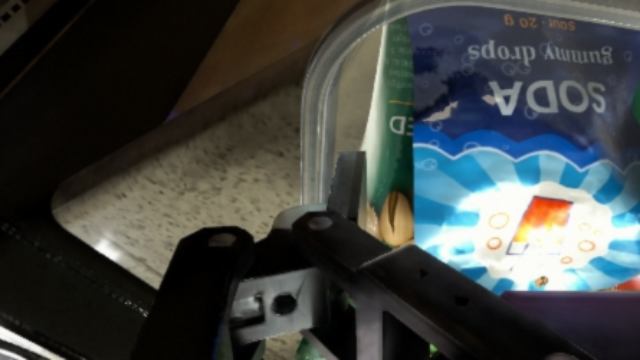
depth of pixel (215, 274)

The depth of pixel (215, 274) is 10.3 cm.

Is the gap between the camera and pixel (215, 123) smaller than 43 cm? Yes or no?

Yes.

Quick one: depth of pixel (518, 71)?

Pixel (518, 71) lies at roughly 14.6 cm from the camera.

